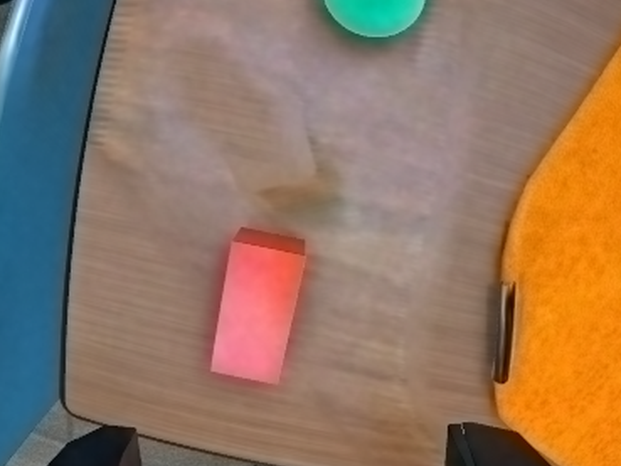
<question>The red arch block near (265, 288), length end to end?</question>
<answer>about 62 mm</answer>
<question>Would you mind estimating how wide the red arch block near (265, 288) is?</question>
<answer>about 29 mm</answer>
<question>I want to know how far the red arch block near (265, 288) is from the camera.</question>
<answer>about 192 mm</answer>
